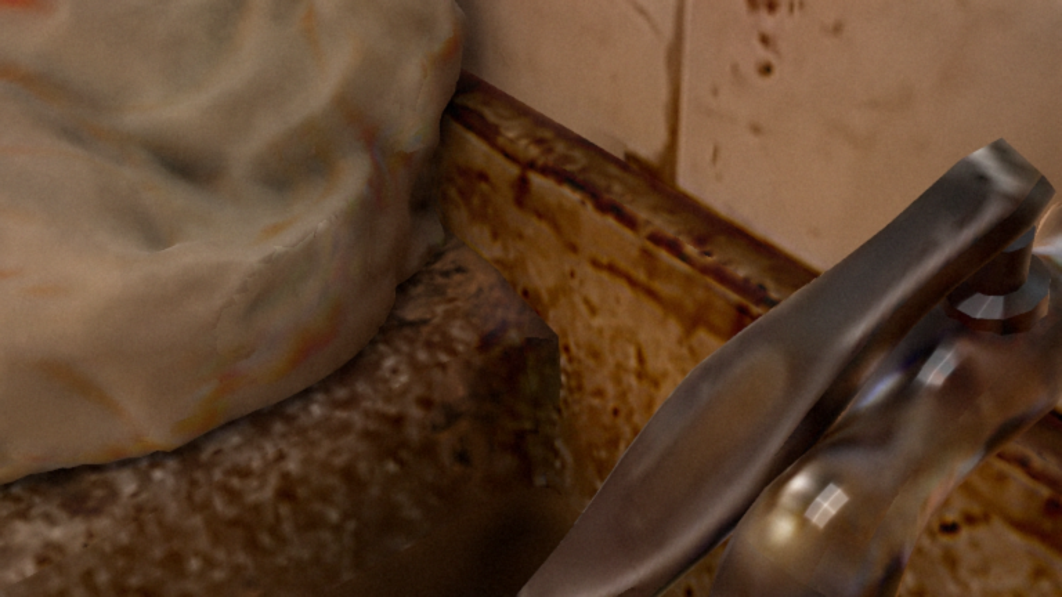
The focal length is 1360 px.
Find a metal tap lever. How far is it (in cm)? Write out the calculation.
Position in the image: (870, 296)
Endpoints: (731, 338), (826, 432)
Apparent span = √((826 − 731)² + (432 − 338)²) = 134 px
Physical span ≈ 1.9 cm
Depth = focal length × physical span / apparent span = 1360 × 1.9 / 134 = 19.3 cm
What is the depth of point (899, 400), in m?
0.179
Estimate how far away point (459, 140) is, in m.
0.415
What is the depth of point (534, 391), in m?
0.415
